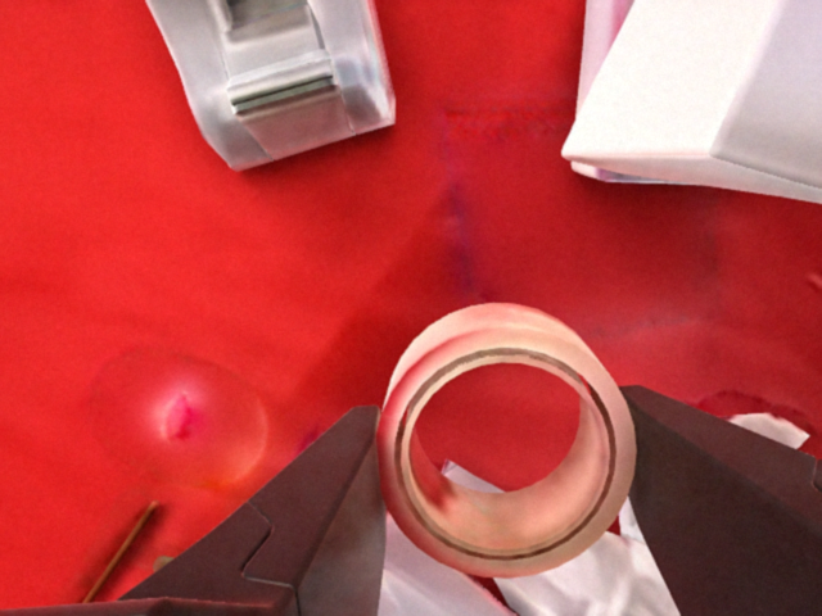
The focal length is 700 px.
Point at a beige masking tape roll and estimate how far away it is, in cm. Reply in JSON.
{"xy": [418, 490], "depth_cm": 10.0}
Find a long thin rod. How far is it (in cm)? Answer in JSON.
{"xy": [132, 535], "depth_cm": 21.8}
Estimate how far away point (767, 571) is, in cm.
7.0
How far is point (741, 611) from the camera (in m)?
0.075
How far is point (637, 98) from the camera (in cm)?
13.8
